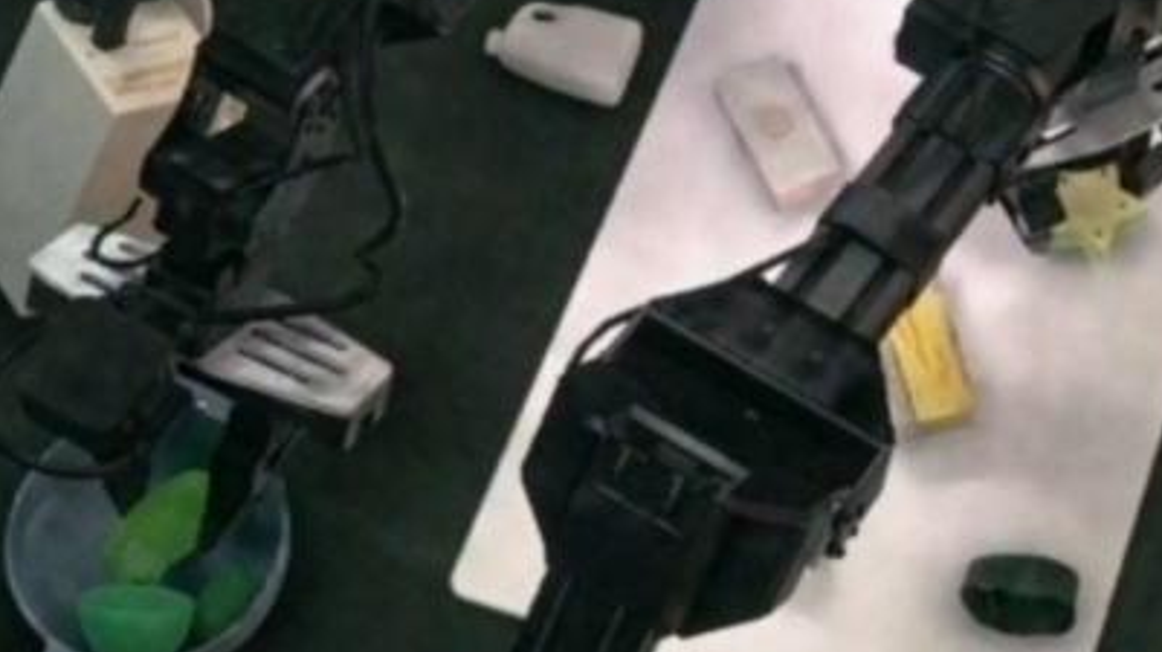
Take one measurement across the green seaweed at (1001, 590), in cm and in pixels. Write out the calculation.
Real size ≈ 5.1 cm
Opposite edges: (962, 585), (1074, 602)
Apparent size = sqrt((1074 - 962)^2 + (602 - 585)^2) = 113 px
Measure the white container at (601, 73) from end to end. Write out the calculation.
Real size ≈ 6.3 cm
Opposite edges: (504, 29), (632, 66)
Apparent size = sqrt((632 - 504)^2 + (66 - 29)^2) = 133 px
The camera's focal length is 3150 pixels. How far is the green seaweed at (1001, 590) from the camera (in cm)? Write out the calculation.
Distance from the camera = focal length * real size / apparent size = 3150 * 5.1 / 113 = 142.2 cm
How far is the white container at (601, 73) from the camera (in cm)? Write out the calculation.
Distance from the camera = focal length * real size / apparent size = 3150 * 6.3 / 133 = 149.2 cm
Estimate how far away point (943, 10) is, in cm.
118.9
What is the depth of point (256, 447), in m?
1.270
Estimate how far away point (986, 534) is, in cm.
138.7
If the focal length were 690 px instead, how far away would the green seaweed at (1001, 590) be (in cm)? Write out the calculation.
Distance from the camera = focal length * real size / apparent size = 690 * 5.1 / 113 = 31.1 cm
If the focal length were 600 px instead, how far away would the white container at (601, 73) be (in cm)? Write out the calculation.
Distance from the camera = focal length * real size / apparent size = 600 * 6.3 / 133 = 28.4 cm
